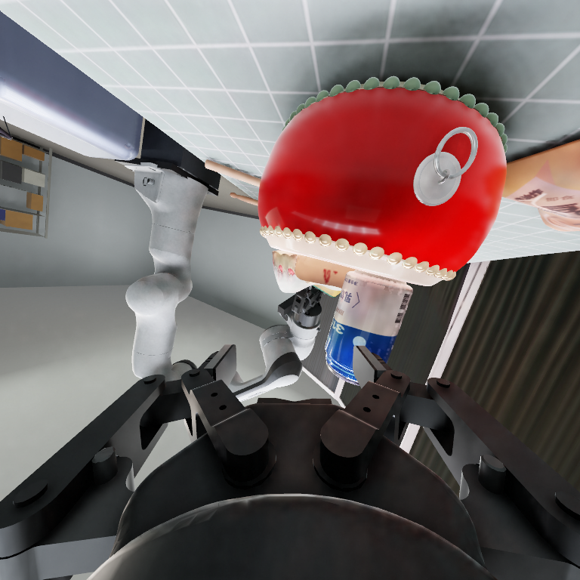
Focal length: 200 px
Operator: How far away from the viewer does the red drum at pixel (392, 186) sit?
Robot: ~12.6 centimeters
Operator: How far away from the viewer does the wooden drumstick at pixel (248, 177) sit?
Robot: ~39.7 centimeters
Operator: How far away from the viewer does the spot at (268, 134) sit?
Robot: ~25.0 centimeters
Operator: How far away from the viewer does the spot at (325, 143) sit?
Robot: ~13.8 centimeters
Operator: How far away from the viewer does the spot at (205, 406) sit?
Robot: ~7.0 centimeters
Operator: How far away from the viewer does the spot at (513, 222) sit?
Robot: ~31.2 centimeters
